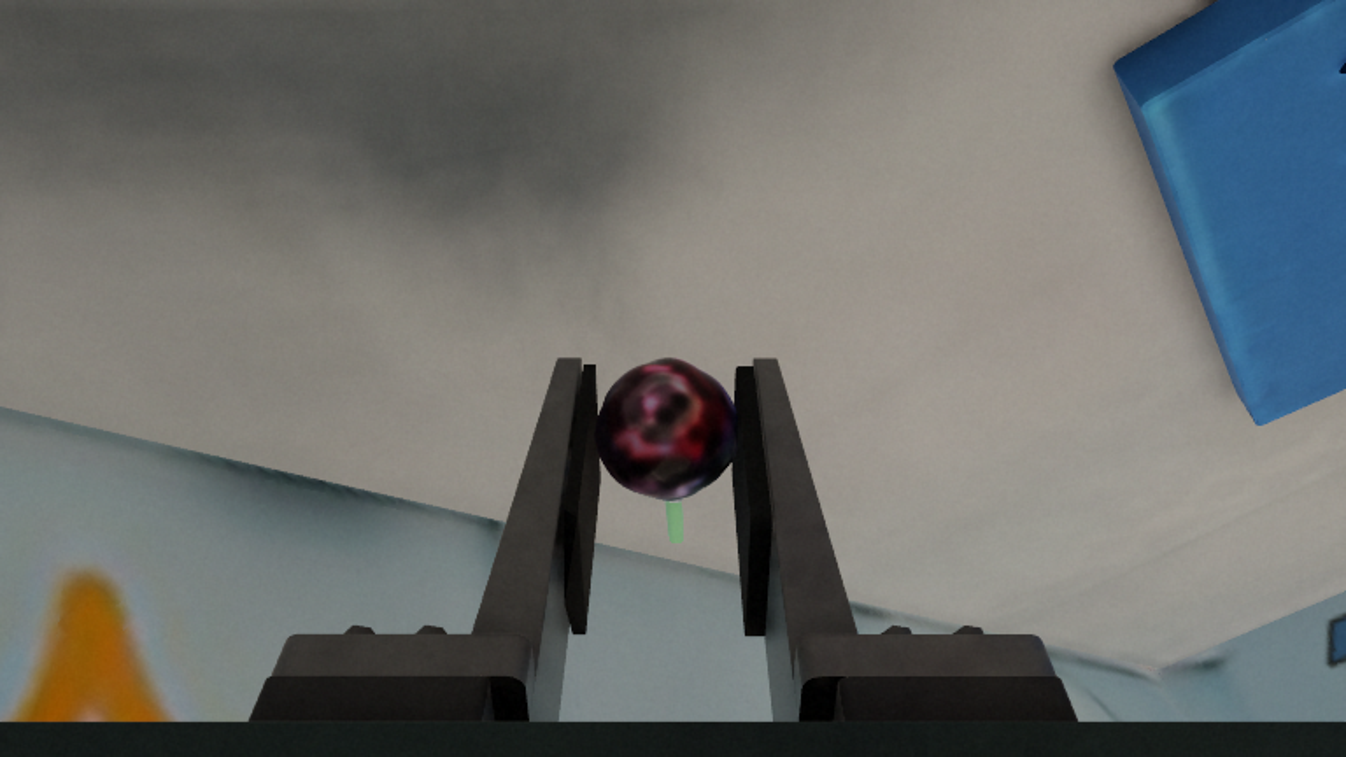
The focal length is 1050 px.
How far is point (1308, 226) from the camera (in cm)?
26.6
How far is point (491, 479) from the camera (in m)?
0.310
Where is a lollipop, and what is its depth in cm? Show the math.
Pixel: (649, 444)
Opposite edges: (630, 490), (704, 371)
Apparent size = √((704 - 630)² + (490 - 371)²) = 140 px
True size ≈ 2.3 cm
Depth = focal length × true size / apparent size = 1050 × 2.3 / 140 = 17.2 cm
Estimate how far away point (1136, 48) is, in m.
0.222
